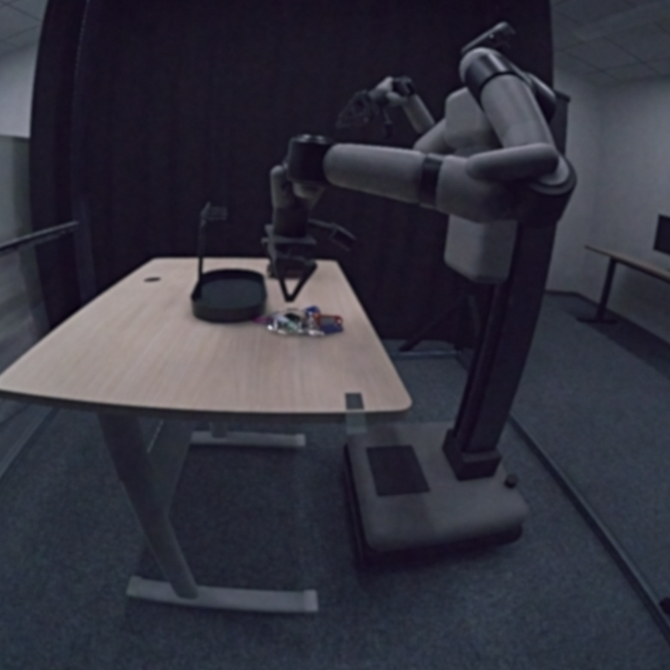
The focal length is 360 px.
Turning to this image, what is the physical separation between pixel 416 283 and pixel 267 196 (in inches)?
41.16

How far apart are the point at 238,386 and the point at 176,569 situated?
52.6 centimetres

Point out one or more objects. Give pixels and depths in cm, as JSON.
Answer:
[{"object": "metal key ring", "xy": [327, 328], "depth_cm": 61.7}, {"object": "black stand", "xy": [240, 302], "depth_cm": 72.4}]

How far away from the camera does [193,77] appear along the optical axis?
61.67 inches

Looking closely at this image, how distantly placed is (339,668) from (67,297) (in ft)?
7.11

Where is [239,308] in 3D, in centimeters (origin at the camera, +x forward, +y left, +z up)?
(61.7, 16.6, 4.5)

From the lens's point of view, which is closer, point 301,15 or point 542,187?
point 542,187

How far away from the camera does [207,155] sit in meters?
1.78

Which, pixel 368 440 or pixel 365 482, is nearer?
pixel 365 482

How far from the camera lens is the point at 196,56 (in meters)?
1.52

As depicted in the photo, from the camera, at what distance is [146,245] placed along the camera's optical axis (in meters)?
1.91

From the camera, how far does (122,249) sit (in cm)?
189.5

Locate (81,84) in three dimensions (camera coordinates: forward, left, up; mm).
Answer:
(1147, 1230, 1205)

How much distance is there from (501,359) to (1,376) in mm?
998

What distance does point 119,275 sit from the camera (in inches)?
76.35

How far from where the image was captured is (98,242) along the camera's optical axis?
182.3 centimetres

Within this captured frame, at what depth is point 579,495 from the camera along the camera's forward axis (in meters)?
1.04

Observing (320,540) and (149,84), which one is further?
(149,84)
